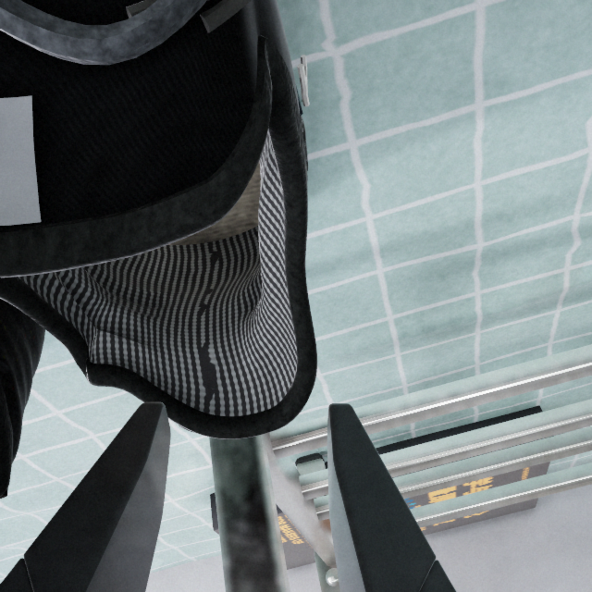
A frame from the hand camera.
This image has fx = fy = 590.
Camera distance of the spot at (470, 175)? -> 0.242 metres
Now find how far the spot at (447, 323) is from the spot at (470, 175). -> 0.102 metres
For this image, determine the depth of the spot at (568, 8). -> 0.192 metres
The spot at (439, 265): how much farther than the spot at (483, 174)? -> 0.042 metres
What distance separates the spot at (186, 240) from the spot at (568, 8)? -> 0.147 metres
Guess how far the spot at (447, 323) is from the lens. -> 0.321 metres
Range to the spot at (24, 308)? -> 0.143 metres
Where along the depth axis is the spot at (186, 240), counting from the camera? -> 0.209 metres
